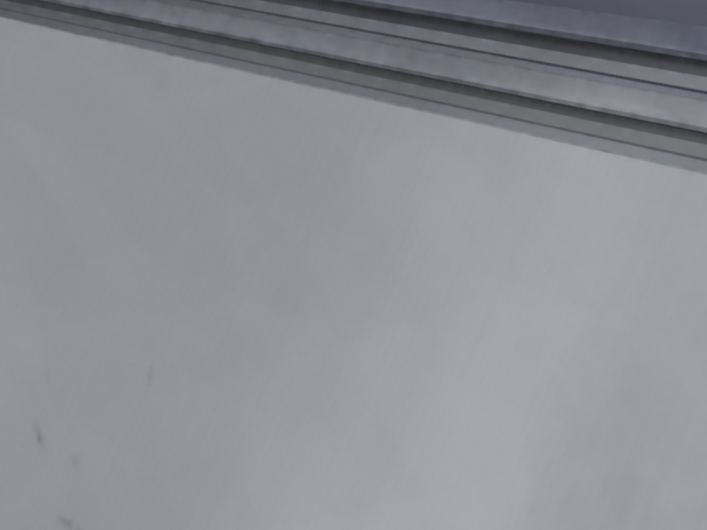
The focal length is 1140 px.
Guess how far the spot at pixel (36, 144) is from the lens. Roughly 52 cm.
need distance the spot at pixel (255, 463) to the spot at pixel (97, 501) Roughly 8 cm.
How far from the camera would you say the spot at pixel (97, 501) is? Roughly 43 cm.
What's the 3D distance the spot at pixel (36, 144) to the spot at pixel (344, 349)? Roughly 21 cm.
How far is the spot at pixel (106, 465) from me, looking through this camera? Roughly 43 cm.
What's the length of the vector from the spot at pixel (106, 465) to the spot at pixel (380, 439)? Roughly 12 cm.
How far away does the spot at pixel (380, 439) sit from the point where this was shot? Roughly 36 cm.
